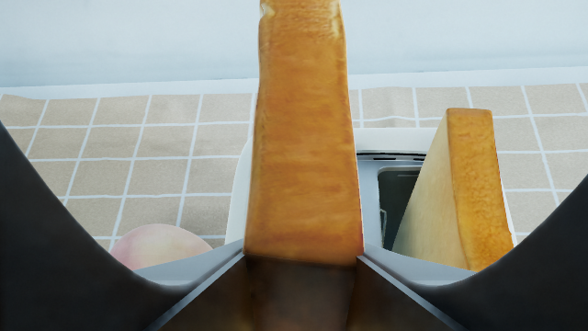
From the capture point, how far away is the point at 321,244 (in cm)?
8.8

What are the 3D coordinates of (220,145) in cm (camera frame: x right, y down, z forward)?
(-6.2, -1.7, 51.2)

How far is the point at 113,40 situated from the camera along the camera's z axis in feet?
1.768

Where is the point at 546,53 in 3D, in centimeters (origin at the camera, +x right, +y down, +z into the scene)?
(22.4, -9.9, 53.9)

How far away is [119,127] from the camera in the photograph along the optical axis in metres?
0.534

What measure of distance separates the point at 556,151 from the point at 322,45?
415 millimetres

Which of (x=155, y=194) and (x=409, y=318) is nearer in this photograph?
(x=409, y=318)

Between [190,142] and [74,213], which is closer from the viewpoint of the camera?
[74,213]

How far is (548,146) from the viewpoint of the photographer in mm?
487

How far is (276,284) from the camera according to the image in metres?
0.093

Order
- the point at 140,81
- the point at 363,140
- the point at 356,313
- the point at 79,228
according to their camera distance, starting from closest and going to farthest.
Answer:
the point at 79,228 < the point at 356,313 < the point at 363,140 < the point at 140,81

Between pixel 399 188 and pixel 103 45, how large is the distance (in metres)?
0.352

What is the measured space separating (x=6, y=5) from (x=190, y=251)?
293 mm

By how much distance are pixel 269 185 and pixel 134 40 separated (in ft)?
1.563

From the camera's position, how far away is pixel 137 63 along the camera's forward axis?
1.835ft

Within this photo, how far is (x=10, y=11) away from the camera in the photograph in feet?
1.696

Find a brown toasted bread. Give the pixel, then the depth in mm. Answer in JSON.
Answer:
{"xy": [322, 180], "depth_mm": 97}

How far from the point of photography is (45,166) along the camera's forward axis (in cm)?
51.0
